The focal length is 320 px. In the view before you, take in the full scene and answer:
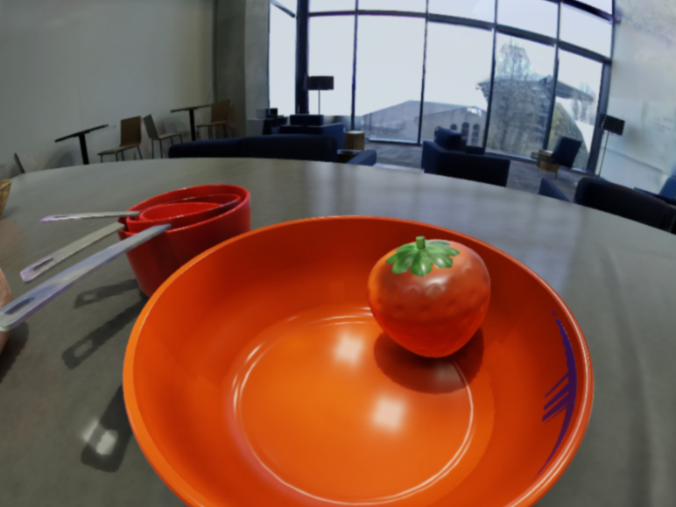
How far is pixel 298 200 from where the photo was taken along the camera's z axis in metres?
0.337

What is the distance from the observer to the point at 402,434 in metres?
0.096

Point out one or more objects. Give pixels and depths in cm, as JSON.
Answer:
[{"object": "bowl", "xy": [571, 383], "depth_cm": 6.6}, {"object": "wicker basket", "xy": [7, 193], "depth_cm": 42.7}, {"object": "small red fruit", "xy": [432, 306], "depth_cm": 9.5}, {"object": "measuring cup", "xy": [44, 289], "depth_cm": 7.7}]

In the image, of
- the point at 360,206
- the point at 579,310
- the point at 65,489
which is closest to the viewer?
the point at 65,489

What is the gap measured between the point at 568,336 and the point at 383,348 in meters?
0.077

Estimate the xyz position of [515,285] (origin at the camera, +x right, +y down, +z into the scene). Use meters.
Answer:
(0.069, 0.012, 0.113)

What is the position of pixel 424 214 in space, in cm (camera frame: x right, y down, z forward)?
(8.1, -3.8, 30.0)

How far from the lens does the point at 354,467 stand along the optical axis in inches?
3.38

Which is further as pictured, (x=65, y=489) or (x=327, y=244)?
(x=327, y=244)

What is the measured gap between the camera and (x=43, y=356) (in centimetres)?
12.7

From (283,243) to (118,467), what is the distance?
0.392 ft

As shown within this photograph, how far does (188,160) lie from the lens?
61.0 cm

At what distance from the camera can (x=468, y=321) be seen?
98 mm

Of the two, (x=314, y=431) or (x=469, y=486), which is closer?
(x=469, y=486)

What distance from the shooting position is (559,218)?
309mm

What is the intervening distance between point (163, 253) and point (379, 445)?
0.138 meters

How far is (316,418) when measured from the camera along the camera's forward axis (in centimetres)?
10.4

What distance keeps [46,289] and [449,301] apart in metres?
0.132
